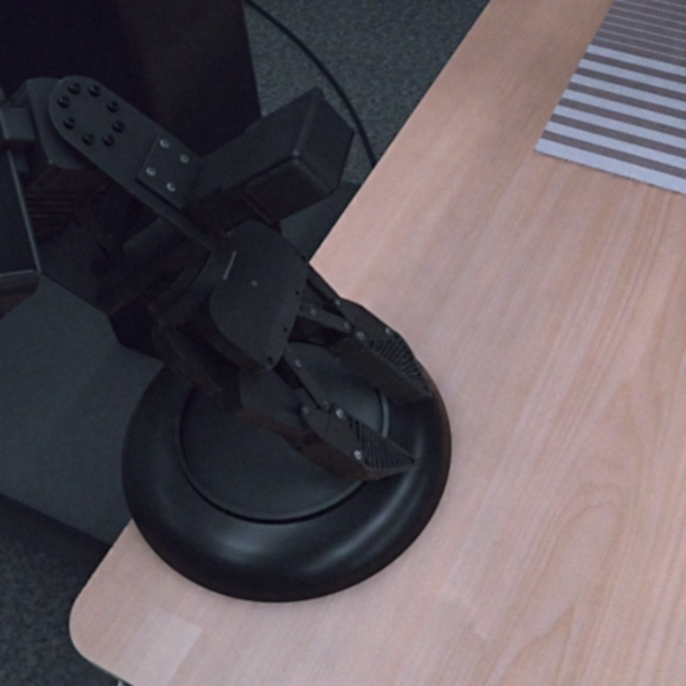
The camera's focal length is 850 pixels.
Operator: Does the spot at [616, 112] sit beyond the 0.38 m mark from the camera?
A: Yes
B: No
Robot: A: Yes
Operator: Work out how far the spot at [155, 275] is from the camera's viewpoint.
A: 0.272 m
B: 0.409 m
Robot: B: 0.409 m
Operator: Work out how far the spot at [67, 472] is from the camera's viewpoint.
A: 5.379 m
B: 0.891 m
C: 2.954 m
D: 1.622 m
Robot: B: 0.891 m
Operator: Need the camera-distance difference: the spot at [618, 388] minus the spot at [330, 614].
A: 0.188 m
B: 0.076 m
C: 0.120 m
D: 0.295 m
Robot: B: 0.076 m
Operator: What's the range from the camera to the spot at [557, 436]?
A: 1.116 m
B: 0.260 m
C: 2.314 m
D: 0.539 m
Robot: D: 0.539 m
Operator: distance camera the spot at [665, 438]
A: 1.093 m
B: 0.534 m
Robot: B: 0.534 m
